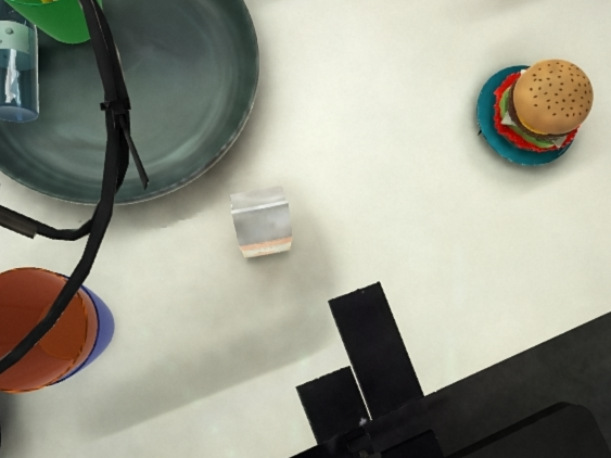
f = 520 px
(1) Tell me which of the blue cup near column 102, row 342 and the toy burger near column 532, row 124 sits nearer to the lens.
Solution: blue cup
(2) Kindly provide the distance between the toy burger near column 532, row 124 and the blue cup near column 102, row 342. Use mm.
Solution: 383
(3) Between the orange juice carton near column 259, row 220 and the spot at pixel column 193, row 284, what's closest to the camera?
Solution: orange juice carton near column 259, row 220
